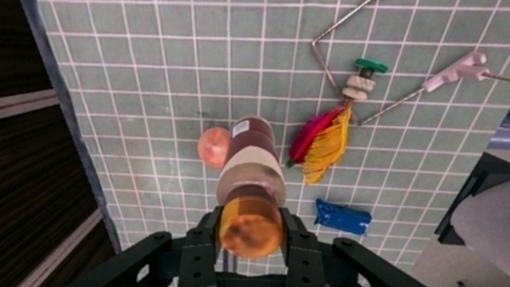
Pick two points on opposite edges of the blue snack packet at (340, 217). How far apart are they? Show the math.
Real size ≈ 9.5 cm
Edges: (317, 211), (368, 224)
Apparent size = √((368 - 317)² + (224 - 211)²) = 53 px
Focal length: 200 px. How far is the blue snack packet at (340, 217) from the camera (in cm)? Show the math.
Distance from the camera = focal length × real size / apparent size = 200 × 9.5 / 53 = 35.8 cm
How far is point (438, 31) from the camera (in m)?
0.26
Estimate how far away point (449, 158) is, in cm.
34.0
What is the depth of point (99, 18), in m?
0.28
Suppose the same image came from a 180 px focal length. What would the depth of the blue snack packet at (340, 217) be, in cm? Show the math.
Distance from the camera = focal length × real size / apparent size = 180 × 9.5 / 53 = 32.3 cm
